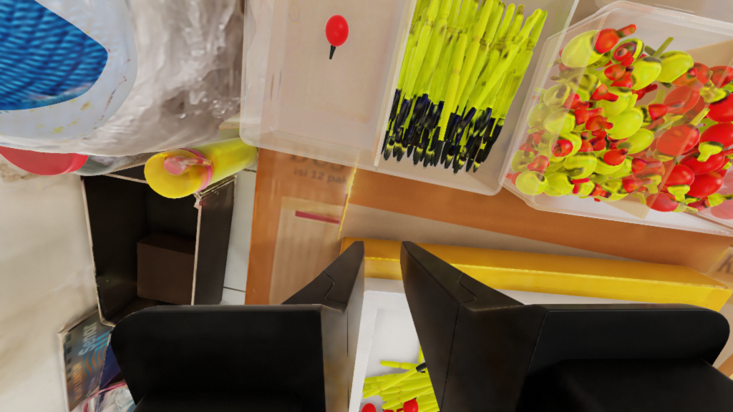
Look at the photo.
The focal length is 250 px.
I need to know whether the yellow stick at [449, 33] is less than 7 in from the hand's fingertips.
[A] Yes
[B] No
A
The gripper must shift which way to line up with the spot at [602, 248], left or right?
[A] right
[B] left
A
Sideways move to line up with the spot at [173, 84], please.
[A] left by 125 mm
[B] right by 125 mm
A
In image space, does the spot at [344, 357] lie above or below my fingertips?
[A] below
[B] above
A
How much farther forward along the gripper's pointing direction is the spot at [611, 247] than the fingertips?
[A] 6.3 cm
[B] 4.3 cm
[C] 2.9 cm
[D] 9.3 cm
A
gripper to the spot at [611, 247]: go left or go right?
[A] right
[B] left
A
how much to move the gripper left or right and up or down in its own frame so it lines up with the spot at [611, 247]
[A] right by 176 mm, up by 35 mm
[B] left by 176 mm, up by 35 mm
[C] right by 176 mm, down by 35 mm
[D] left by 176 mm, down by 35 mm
C
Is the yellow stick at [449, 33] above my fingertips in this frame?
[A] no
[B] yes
B
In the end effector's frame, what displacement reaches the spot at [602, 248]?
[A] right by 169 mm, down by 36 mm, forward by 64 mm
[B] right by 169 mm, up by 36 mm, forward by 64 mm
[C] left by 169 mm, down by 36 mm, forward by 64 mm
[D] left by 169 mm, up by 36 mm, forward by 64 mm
A
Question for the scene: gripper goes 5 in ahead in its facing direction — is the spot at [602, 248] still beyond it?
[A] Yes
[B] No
B
